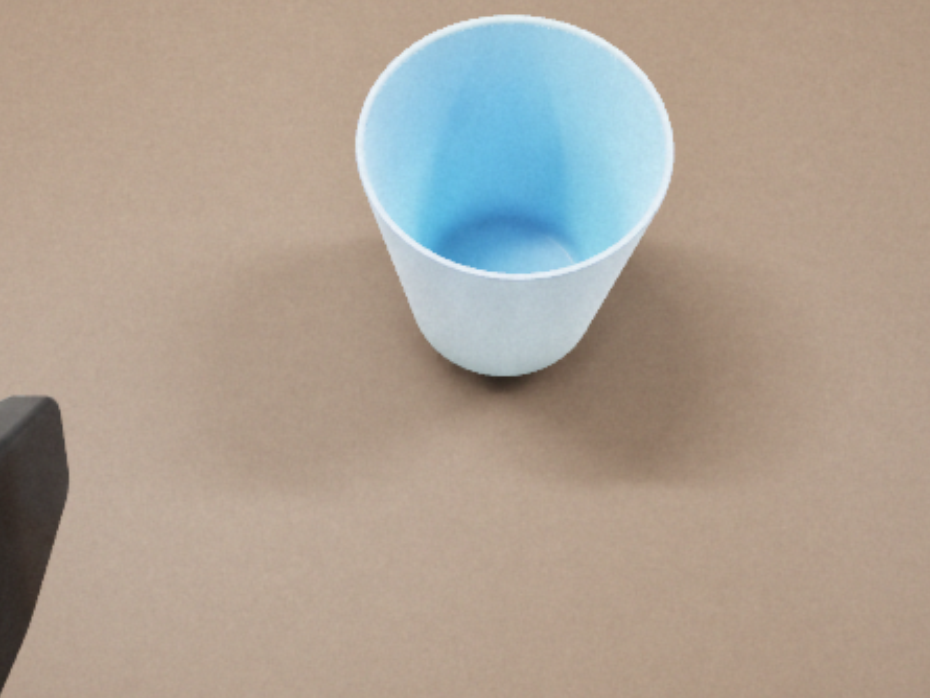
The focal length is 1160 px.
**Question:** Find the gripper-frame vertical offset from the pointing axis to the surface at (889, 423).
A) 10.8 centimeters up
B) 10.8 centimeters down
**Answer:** B

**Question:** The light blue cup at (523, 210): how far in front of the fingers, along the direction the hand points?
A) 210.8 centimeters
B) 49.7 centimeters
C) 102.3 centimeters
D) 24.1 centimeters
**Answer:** D

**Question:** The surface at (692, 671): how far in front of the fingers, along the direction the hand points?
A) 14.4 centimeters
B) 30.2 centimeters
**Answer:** A

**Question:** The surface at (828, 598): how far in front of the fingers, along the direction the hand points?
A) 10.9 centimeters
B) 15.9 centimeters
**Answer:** B

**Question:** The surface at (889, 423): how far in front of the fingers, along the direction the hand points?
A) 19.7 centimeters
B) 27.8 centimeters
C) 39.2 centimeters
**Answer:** A

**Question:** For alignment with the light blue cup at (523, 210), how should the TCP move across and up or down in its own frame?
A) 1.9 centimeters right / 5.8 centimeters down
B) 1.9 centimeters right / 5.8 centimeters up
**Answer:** A

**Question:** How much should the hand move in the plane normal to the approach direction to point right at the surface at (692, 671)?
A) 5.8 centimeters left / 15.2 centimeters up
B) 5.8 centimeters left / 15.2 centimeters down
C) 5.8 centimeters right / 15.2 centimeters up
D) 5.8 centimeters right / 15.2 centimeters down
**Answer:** D

